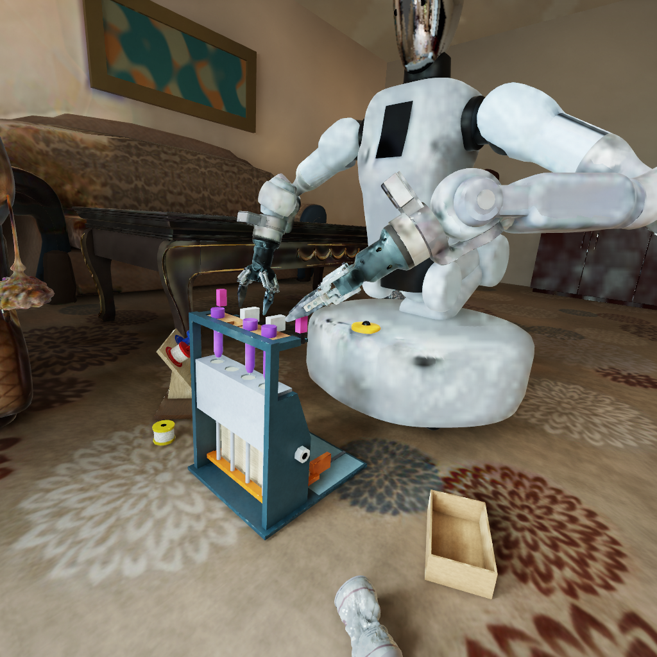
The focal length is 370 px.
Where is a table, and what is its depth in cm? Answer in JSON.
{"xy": [153, 249], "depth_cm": 129.1}
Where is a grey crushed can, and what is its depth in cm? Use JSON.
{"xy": [358, 609], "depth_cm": 47.1}
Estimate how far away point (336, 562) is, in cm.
57.6
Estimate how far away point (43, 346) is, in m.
1.386
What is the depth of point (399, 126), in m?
0.812
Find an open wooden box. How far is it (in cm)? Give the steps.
Position in the image: (453, 544)
Edge pixels: (460, 590), (464, 497)
Apparent span = √((464 − 460)² + (590 − 497)²) = 93 px
True span ≈ 15.6 cm
Depth = focal length × true span / apparent span = 370 × 15.6 / 93 = 62.1 cm
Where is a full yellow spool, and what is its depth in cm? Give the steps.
Position in the image: (161, 430)
Edge pixels: (163, 420), (164, 445)
Apparent span = √((164 − 163)² + (445 − 420)²) = 25 px
True span ≈ 5.7 cm
Depth = focal length × true span / apparent span = 370 × 5.7 / 25 = 84.4 cm
